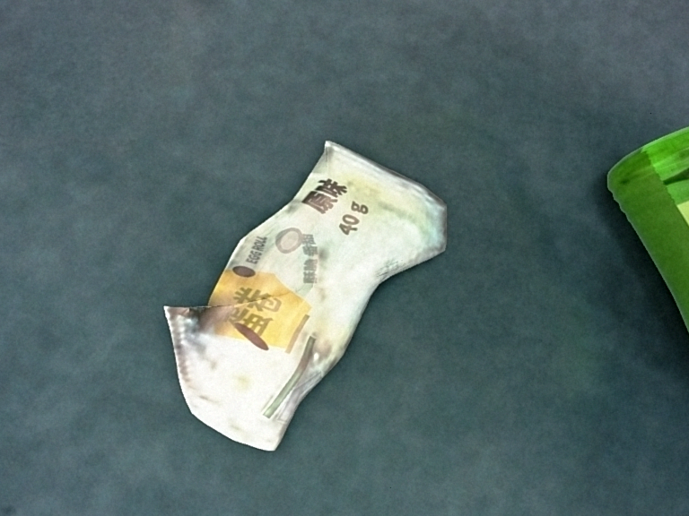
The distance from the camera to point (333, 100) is 26.4 centimeters.
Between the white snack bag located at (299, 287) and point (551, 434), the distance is 18.0 centimeters.
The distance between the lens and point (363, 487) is 20.9 centimeters.
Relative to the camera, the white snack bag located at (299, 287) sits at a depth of 21.4 centimeters.
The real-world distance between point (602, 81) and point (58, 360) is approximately 43.6 centimeters.
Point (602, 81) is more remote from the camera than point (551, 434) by 5.9 centimeters.
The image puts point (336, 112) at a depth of 26.2 centimeters.
